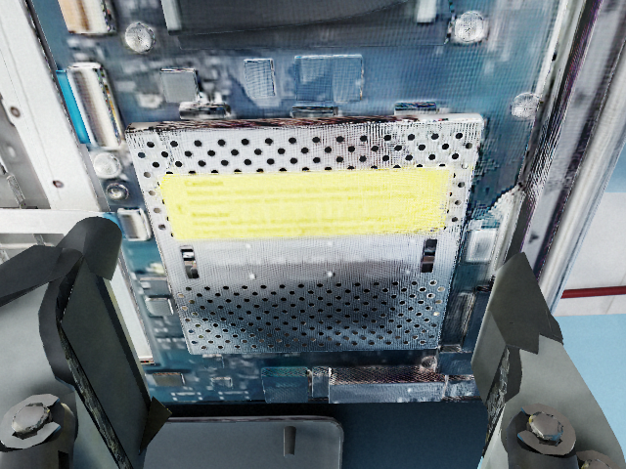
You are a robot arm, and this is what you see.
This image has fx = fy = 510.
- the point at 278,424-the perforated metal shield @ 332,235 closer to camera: The perforated metal shield @ 332,235.
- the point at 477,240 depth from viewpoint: 138 mm.
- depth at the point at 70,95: 110 mm.
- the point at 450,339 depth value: 166 mm.
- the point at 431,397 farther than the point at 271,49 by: 72 mm.
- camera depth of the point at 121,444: 109 mm.
